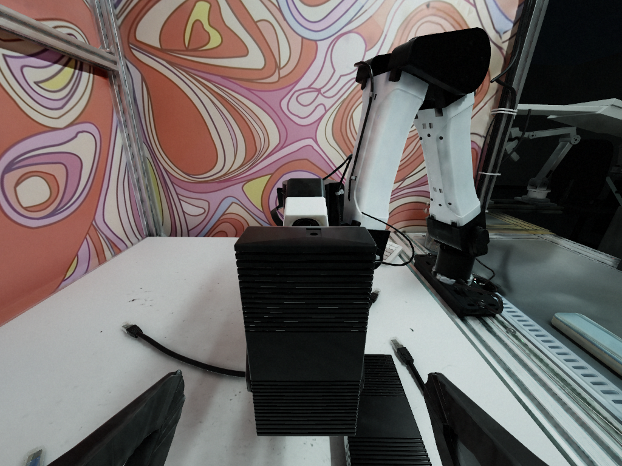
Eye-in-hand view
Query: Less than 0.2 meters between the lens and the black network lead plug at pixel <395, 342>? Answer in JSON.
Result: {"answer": false}
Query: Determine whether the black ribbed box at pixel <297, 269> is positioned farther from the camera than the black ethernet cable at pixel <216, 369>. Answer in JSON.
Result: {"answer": false}
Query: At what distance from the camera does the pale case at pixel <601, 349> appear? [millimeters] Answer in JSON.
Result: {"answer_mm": 325}
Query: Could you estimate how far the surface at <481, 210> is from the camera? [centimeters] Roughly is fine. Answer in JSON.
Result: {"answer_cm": 40}
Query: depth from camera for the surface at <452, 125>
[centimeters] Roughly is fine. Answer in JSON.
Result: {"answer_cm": 31}
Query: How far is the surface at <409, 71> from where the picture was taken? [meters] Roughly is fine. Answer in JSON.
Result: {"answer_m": 0.25}
